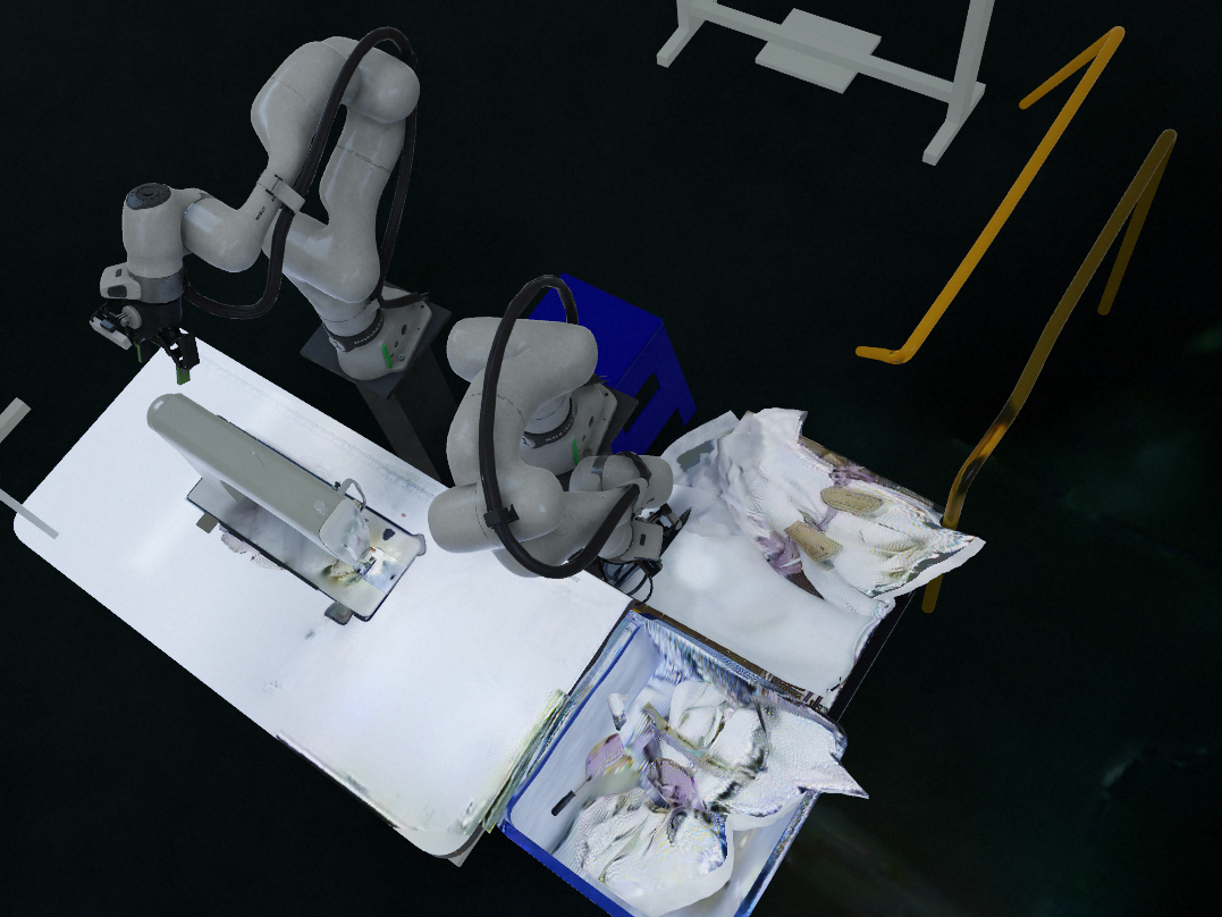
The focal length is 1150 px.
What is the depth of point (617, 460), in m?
2.054
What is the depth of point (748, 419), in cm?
244.2
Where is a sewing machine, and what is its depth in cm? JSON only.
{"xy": [301, 539], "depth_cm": 225.2}
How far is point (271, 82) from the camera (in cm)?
188.9
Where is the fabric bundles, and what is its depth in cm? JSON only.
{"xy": [849, 507], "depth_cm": 223.0}
